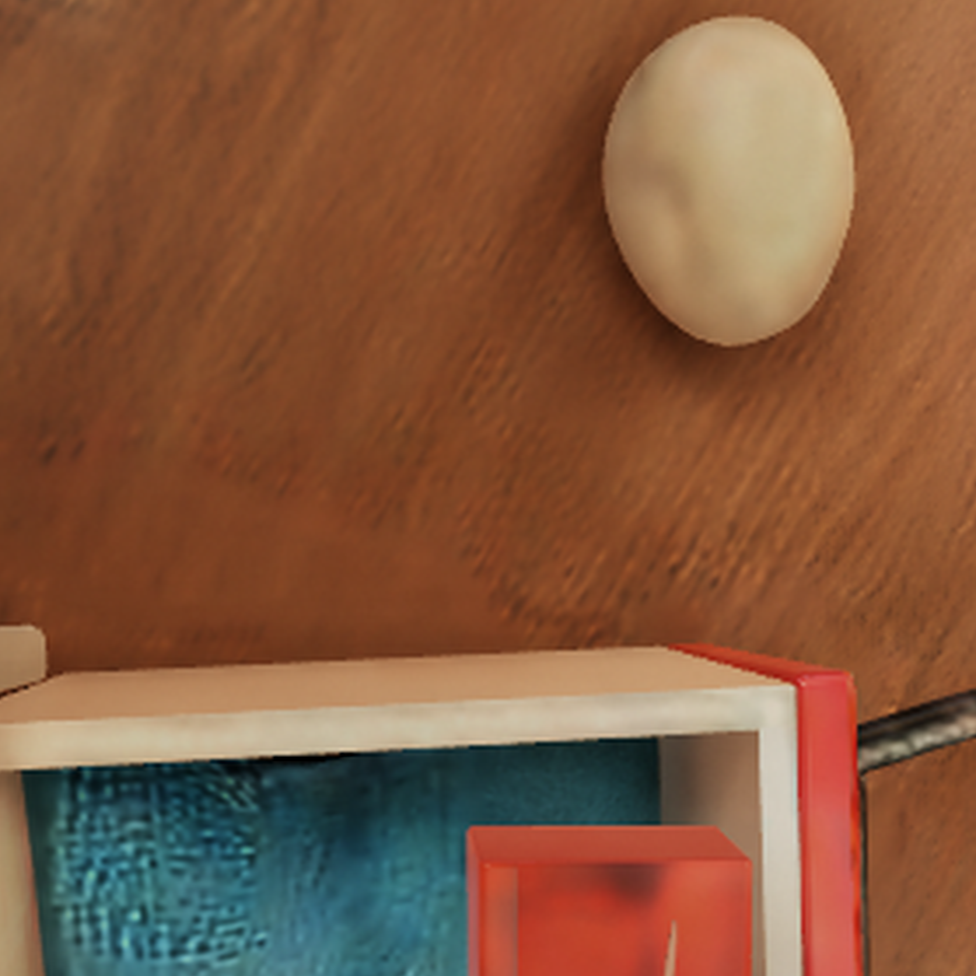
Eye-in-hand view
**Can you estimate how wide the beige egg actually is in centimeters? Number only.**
4.3

